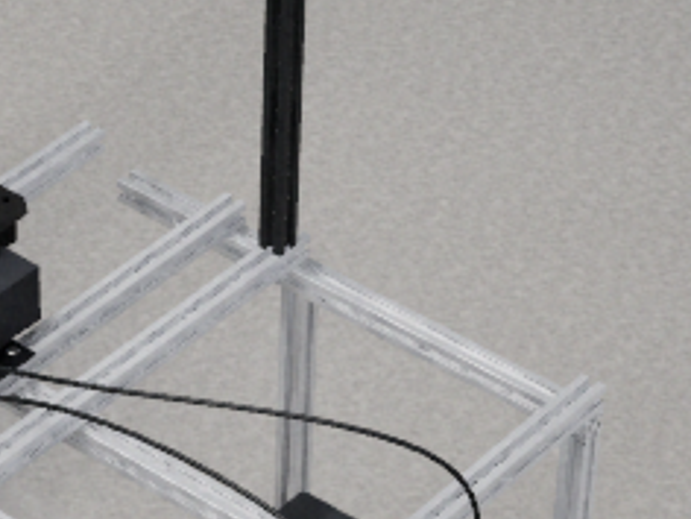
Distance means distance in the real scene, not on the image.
Pixel x=16, y=365 to pixel x=297, y=109, how far?
=> approximately 0.9 feet
camera to pixel x=276, y=180 distance pls
=> approximately 8.5 feet
Distance of pixel x=185, y=306 from the lens?
=> approximately 8.5 feet
